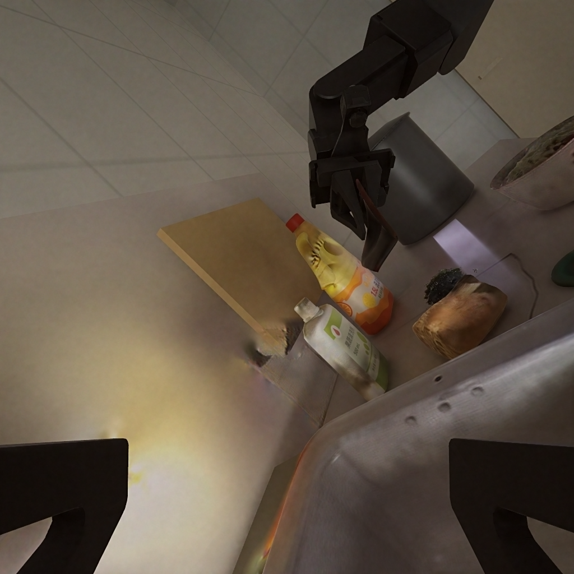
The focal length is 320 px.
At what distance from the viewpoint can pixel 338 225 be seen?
125.3cm

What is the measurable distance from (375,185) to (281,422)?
0.343 metres

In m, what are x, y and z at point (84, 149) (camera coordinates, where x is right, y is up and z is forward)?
(-0.352, 0.238, 0.551)

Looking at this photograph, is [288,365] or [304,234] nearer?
[288,365]

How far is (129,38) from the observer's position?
1.041 metres

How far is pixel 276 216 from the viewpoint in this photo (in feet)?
2.922

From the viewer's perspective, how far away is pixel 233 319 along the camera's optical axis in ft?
1.734

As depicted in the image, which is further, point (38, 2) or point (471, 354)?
point (38, 2)

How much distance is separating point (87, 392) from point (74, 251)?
0.194 meters

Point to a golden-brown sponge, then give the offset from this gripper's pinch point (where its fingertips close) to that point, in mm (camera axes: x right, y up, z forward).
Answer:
(461,330), offset (191, -8, 279)

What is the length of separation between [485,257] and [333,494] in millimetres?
425

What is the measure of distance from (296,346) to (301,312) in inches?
6.07

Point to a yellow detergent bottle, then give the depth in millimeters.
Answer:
[319,253], 643 millimeters

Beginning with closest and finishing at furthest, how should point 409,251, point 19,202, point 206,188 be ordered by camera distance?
point 19,202 < point 206,188 < point 409,251

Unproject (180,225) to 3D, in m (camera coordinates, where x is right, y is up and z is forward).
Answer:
(-0.191, 0.110, 0.566)

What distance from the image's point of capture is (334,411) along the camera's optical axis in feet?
1.674

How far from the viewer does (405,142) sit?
81.8 cm

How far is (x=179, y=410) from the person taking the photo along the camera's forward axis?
0.372 meters

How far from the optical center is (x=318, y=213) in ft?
3.872
